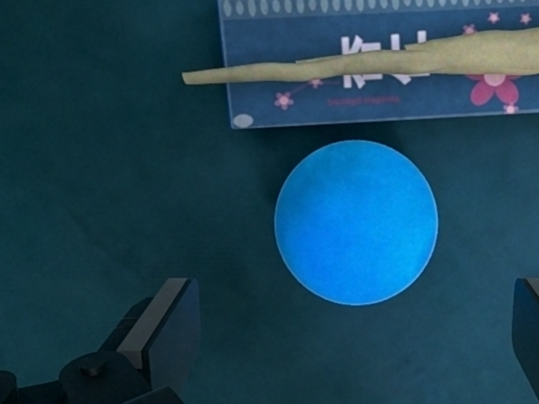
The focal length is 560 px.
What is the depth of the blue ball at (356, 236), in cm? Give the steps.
Actual size ~ 5.9 cm
Edge pixels: (356, 140), (356, 305)
Size in pixels = 305 - 140 = 165 px
Depth = focal length * actual size / size in pixels = 560 * 5.9 / 165 = 20.0 cm
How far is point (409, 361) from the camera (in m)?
0.270
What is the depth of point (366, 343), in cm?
26.6
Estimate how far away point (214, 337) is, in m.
0.258
